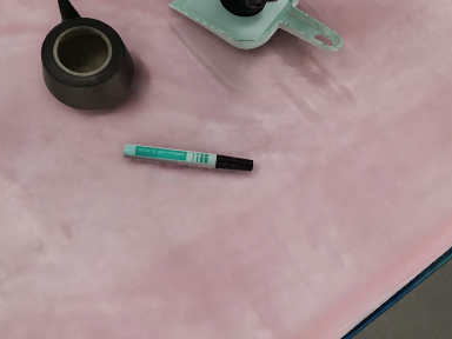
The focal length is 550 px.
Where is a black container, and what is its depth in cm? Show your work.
Pixel: (85, 78)
Endpoints: (59, 101), (106, 23)
Size in the image = √((106 − 59)² + (101 − 23)²) = 91 px
Physical size ≈ 9.9 cm
Depth = focal length × physical size / size in the image = 550 × 9.9 / 91 = 59.8 cm
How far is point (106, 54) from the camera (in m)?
0.648
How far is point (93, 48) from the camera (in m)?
0.647
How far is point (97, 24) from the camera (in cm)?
60.3
